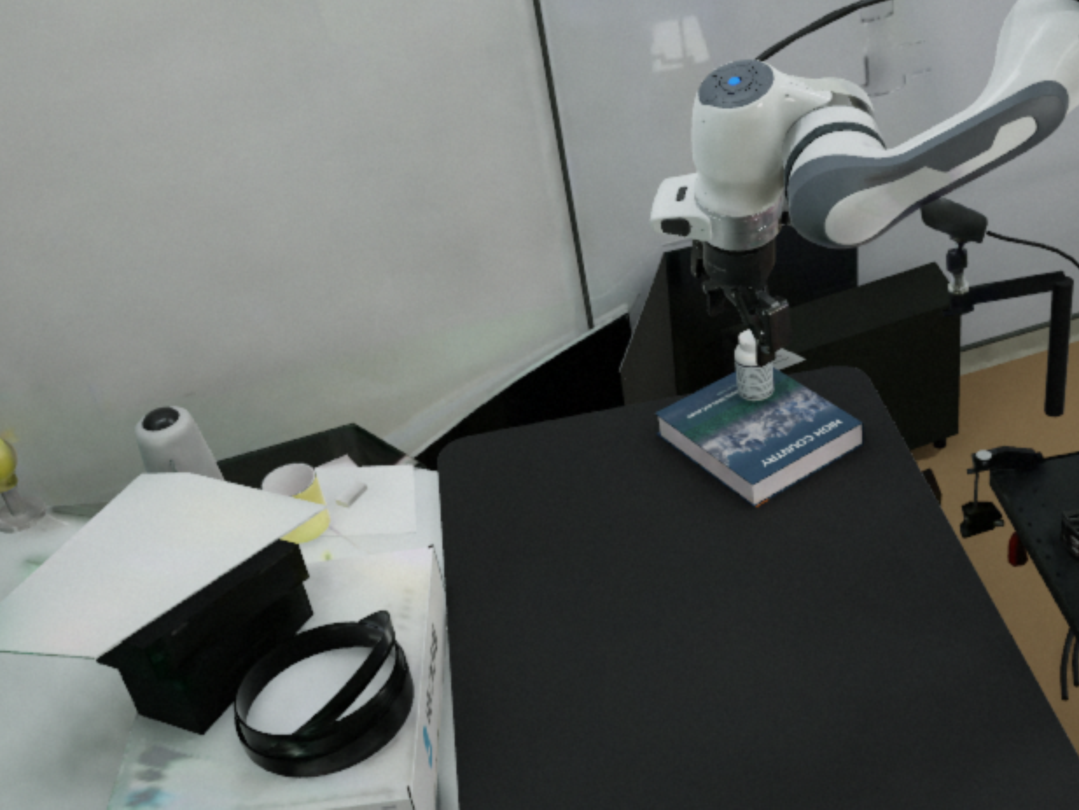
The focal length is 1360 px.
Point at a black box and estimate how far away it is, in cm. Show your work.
Pixel: (275, 572)
Opposite edges: (126, 671), (302, 554)
Apparent size = sqrt((302 - 126)**2 + (671 - 554)**2) = 211 px
Real size ~ 23.6 cm
Distance = focal length * real size / apparent size = 1360 * 23.6 / 211 = 152.1 cm
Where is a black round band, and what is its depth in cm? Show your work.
Pixel: (341, 737)
Opposite edges: (236, 730), (410, 671)
Apparent size = sqrt((410 - 236)**2 + (730 - 671)**2) = 184 px
Real size ~ 20.3 cm
Distance = focal length * real size / apparent size = 1360 * 20.3 / 184 = 150.0 cm
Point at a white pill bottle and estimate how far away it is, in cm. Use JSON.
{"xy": [756, 385], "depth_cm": 204.5}
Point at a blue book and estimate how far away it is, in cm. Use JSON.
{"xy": [735, 446], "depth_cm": 197.9}
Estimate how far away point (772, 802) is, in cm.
151.5
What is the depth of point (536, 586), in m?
1.851
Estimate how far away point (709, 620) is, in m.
1.759
